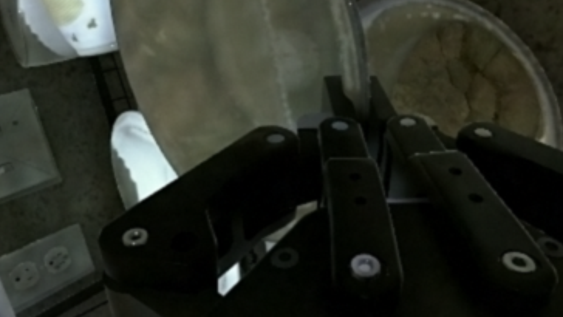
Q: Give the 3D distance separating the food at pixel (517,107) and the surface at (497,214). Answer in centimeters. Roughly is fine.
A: 18
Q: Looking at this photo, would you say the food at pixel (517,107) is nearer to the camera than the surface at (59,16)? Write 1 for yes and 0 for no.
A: 1
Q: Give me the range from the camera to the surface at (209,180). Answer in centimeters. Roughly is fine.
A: 10
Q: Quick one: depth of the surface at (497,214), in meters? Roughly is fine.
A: 0.09
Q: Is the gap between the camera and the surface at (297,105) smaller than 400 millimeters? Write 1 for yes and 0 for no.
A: 1
